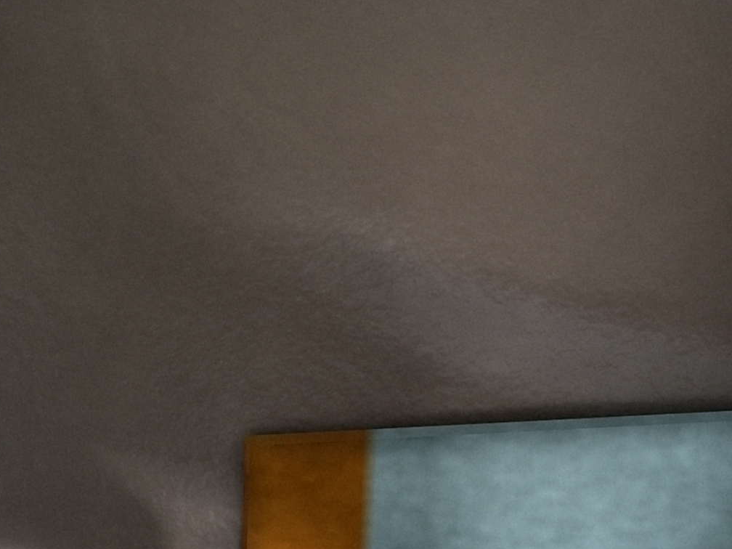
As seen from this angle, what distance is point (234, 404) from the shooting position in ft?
0.533

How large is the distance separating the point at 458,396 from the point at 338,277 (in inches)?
1.22

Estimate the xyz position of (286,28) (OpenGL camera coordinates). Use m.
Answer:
(-0.014, 0.042, -0.154)

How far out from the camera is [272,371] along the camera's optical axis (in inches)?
6.38

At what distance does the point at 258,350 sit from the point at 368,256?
2.6 centimetres

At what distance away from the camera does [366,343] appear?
0.162m

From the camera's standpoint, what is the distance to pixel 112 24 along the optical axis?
153 mm

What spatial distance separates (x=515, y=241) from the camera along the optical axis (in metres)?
0.158

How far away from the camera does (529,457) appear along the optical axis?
15.9cm

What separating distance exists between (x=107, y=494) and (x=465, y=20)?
0.107m

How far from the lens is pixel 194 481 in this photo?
0.539 ft

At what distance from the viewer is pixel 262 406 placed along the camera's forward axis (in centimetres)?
16.3

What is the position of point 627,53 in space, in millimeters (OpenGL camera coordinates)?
(46, 38, -156)

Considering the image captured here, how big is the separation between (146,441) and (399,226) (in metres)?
0.060

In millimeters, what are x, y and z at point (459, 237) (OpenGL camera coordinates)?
(16, 7, -158)

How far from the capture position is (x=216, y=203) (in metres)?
0.158

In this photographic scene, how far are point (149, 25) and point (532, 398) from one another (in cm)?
9.4

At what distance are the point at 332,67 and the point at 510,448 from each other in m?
0.074
